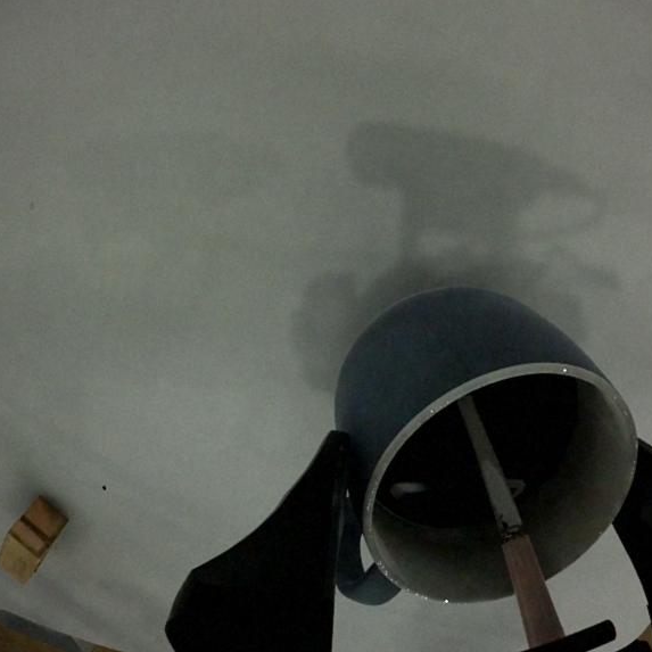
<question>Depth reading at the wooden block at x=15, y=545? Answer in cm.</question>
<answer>19.8 cm.</answer>
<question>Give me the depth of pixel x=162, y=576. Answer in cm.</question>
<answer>25.3 cm.</answer>
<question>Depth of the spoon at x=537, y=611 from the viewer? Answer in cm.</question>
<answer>8.4 cm.</answer>
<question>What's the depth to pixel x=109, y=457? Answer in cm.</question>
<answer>22.4 cm.</answer>
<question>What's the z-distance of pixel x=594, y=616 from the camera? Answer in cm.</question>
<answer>26.1 cm.</answer>
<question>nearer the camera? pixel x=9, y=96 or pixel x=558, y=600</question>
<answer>Pixel x=9, y=96.</answer>
